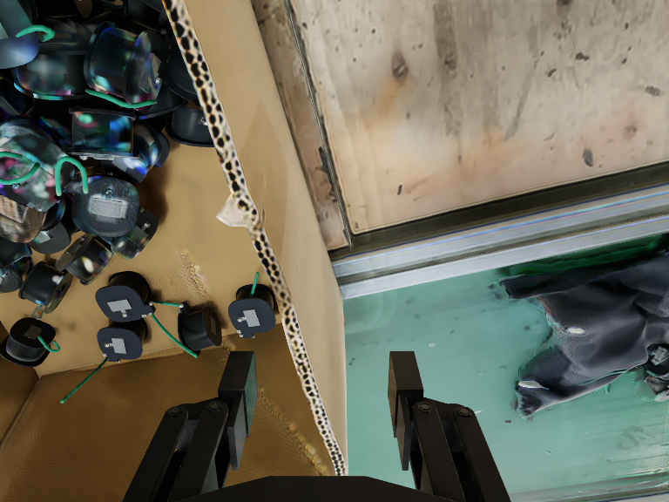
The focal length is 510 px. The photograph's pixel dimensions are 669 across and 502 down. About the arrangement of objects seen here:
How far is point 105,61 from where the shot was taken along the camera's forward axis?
0.22m

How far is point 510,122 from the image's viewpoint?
35.6 centimetres

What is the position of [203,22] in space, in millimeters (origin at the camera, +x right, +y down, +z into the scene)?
(-44, -78, 172)

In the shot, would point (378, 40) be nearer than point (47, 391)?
Yes

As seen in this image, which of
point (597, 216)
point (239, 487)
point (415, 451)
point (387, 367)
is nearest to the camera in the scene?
point (239, 487)

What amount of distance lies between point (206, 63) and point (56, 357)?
38.5 cm

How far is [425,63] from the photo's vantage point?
333 millimetres

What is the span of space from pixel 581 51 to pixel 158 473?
0.34m

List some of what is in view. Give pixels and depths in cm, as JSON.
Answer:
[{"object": "black component", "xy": [122, 337], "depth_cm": 40.4}, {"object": "coil component", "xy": [138, 74], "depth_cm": 23.1}, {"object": "dark grey cloth", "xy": [571, 363], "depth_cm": 46.7}]

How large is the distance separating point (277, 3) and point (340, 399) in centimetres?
24.0

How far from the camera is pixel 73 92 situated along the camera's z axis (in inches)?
9.06

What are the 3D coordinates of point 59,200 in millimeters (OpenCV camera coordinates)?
(-143, -26, 263)

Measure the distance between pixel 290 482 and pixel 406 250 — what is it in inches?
11.87

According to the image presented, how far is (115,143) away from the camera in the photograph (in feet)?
0.84

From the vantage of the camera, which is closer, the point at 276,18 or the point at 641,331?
the point at 276,18

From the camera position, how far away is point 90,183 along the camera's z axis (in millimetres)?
286

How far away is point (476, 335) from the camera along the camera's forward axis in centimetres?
49.1

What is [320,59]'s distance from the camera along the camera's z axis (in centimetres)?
33.2
